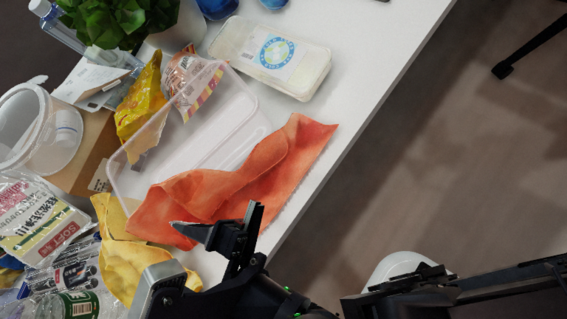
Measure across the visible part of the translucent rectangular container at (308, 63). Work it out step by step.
Real size ≈ 10.1 cm
Opposite edges: (258, 79), (282, 31)
Apparent size = √((282 − 258)² + (79 − 31)²) = 54 px
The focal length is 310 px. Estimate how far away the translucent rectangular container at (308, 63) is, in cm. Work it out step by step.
Distance = focal length × real size ÷ apparent size = 310 × 10.1 ÷ 54 = 58.0 cm
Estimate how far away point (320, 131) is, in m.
0.500
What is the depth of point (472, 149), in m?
1.115
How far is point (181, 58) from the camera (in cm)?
56.7
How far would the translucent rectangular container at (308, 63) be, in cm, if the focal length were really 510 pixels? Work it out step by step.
Distance = focal length × real size ÷ apparent size = 510 × 10.1 ÷ 54 = 95.4 cm
